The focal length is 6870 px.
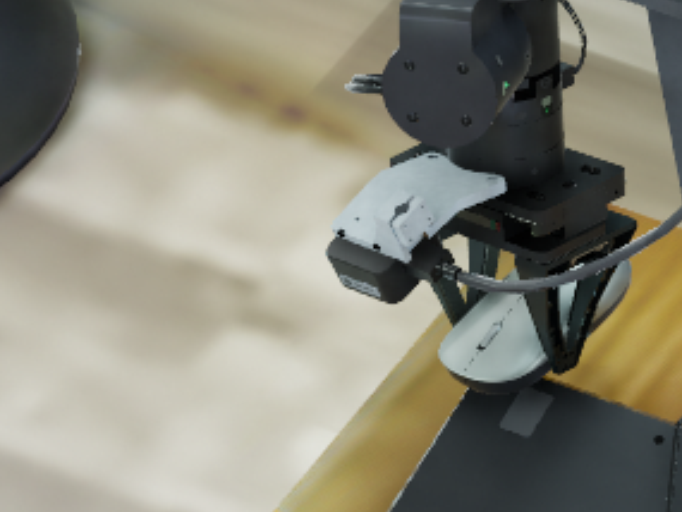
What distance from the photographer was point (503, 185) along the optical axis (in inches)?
129.53

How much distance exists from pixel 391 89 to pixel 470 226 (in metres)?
0.12

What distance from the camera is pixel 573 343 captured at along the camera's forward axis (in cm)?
334.5

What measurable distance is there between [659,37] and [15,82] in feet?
3.69

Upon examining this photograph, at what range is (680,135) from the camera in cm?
370.9

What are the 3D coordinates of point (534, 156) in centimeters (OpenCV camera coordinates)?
(9.3, -4.8, 329.9)

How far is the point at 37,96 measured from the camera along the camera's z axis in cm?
470.8

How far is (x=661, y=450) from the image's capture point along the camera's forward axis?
3.32m

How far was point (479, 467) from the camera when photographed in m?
3.34

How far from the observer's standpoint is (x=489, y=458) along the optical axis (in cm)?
334.1

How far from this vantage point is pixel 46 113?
15.433ft

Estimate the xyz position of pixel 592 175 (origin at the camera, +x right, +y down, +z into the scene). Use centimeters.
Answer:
(12.1, -3.9, 331.0)

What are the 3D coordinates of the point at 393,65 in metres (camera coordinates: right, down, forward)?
(0.025, -0.089, 3.211)

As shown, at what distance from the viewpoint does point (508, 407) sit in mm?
3355
